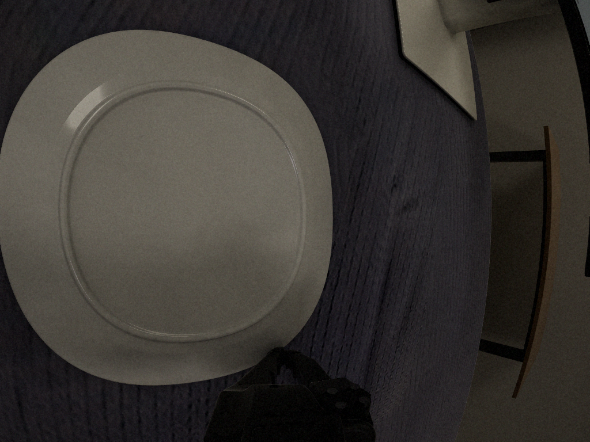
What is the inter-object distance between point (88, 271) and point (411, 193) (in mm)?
262

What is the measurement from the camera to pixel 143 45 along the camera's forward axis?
120 millimetres

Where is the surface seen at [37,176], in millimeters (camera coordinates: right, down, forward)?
(-109, -19, 95)

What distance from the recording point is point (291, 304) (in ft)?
0.578

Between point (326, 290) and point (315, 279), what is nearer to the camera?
point (315, 279)

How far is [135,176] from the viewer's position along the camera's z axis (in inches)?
4.66

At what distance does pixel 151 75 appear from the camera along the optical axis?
4.66 inches

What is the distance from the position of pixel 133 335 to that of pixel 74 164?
3.17 inches

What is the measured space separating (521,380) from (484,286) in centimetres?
143.4

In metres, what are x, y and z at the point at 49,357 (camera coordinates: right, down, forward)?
(-0.124, 0.069, 0.107)

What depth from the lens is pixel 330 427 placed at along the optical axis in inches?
2.97

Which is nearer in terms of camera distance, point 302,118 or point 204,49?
point 204,49

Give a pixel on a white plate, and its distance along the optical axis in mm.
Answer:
(196, 200), 136 mm

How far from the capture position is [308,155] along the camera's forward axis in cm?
17.8

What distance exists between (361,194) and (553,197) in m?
1.610

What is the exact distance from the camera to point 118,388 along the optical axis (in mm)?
129

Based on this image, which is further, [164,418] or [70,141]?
[164,418]

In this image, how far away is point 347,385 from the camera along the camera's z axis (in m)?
0.114
